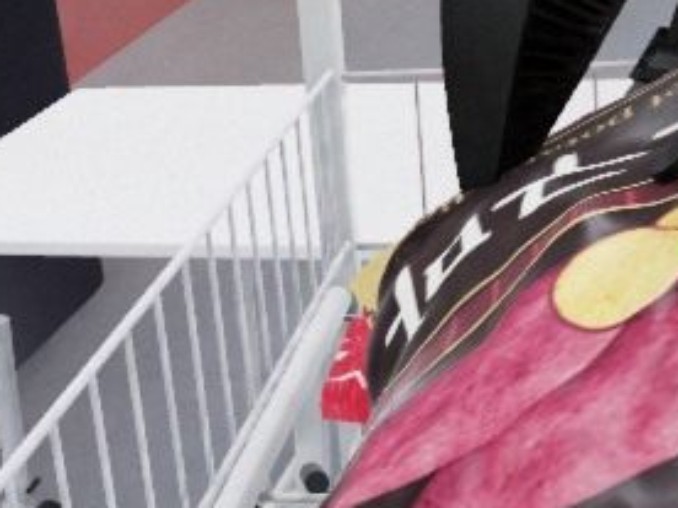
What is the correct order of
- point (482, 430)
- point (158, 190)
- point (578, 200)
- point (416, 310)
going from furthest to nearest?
point (158, 190) → point (416, 310) → point (578, 200) → point (482, 430)

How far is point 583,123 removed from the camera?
33.7cm

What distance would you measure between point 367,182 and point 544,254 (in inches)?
49.59

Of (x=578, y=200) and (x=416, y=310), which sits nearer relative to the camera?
(x=578, y=200)

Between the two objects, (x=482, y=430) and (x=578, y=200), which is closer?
(x=482, y=430)

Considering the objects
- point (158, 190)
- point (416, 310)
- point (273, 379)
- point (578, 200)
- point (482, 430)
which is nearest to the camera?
point (482, 430)

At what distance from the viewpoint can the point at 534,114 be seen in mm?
333

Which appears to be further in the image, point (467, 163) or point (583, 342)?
point (467, 163)

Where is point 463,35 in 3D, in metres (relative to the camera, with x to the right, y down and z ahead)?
(0.026, -0.047, 0.332)

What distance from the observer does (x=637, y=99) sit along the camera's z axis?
33.0 centimetres

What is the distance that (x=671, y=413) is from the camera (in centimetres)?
21.3

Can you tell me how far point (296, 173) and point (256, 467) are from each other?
42.44 inches

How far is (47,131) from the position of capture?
1.81m

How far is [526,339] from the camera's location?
0.25 meters

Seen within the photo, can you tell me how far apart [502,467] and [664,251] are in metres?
0.04

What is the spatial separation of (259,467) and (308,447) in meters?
1.11

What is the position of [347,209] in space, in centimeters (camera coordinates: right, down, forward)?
(0.4, -1.9, 65.5)

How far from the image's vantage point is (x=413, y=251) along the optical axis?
0.34m

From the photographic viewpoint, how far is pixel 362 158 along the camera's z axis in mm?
1612

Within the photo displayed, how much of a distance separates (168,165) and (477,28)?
4.341 feet

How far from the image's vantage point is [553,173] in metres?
0.31

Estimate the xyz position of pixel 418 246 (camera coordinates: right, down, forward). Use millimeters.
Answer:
(17, -2, 337)

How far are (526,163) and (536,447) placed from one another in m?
0.12
